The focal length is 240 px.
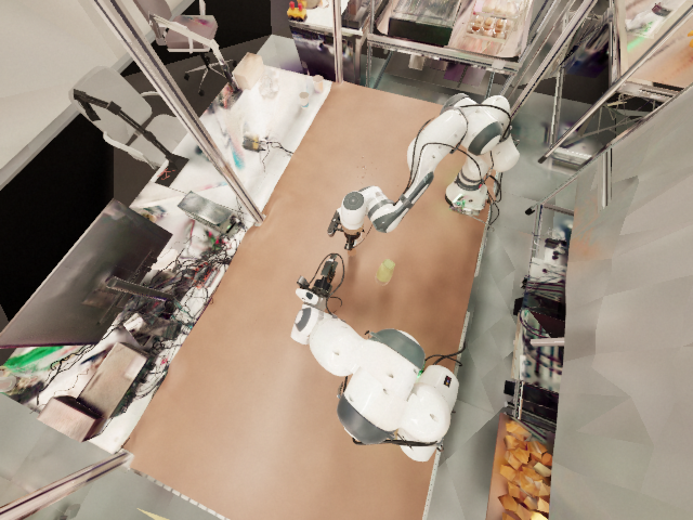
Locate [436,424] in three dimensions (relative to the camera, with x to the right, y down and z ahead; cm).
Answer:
(16.6, 30.1, 43.6)

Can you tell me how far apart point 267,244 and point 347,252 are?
1.410 feet

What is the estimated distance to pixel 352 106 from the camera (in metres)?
1.631

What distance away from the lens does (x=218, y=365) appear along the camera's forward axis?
3.542 feet

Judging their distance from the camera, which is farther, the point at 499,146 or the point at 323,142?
the point at 323,142

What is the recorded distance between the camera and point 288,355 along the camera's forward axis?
1089 millimetres

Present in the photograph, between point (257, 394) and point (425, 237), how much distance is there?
1.105 m

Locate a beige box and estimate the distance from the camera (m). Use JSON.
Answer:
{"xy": [246, 72], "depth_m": 1.648}

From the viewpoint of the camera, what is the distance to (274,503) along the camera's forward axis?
2.984ft

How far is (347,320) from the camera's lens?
44.90 inches

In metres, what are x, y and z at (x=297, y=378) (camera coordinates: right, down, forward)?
(-0.219, 0.526, 1.056)

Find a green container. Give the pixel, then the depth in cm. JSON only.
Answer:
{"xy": [382, 280], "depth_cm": 109.1}

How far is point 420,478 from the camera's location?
0.929 meters

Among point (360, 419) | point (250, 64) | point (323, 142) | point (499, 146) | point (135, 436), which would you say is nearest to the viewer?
point (360, 419)

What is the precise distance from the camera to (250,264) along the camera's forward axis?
4.084 ft

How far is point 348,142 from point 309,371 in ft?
4.400

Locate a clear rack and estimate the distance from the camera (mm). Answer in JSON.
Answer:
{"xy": [474, 12], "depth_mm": 1704}

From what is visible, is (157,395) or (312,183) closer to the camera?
(157,395)

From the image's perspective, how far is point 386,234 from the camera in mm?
1294

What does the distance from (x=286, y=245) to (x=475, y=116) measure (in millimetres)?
976
